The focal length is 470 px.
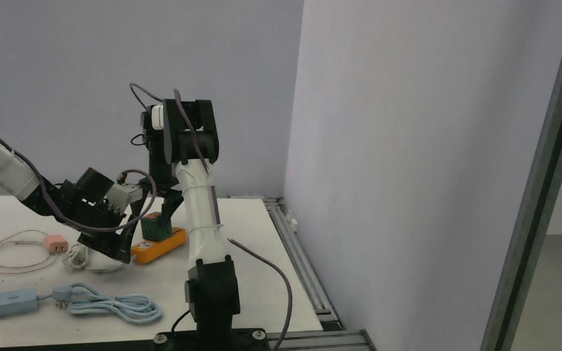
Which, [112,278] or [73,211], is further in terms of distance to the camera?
[112,278]

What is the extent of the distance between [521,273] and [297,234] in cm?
90.5

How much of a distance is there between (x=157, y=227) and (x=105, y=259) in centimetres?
14.1

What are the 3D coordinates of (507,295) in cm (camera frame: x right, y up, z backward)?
(28.3, -15.0, -58.3)

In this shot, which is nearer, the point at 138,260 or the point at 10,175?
the point at 10,175

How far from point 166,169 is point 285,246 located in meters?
0.425

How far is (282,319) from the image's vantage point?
37.81 inches

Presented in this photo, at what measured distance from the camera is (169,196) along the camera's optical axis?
1.105 meters

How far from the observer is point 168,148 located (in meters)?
0.871

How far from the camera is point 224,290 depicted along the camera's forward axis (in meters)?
0.797

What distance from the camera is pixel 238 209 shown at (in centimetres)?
148.0

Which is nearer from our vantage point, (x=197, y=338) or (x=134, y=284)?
(x=197, y=338)

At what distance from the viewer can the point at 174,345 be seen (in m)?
0.818

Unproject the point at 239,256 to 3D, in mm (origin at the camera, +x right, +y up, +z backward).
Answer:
(-107, -207, -1194)

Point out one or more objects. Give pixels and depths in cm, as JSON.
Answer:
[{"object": "pink plug", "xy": [52, 242], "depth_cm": 110.4}, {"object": "light blue power strip", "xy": [13, 306], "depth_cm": 88.3}, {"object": "orange power strip", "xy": [138, 255], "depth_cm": 110.0}, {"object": "dark green plug adapter", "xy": [148, 224], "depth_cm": 113.7}]

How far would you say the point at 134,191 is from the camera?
100.2 centimetres

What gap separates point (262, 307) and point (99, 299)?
330 millimetres

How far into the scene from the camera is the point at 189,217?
2.761 feet
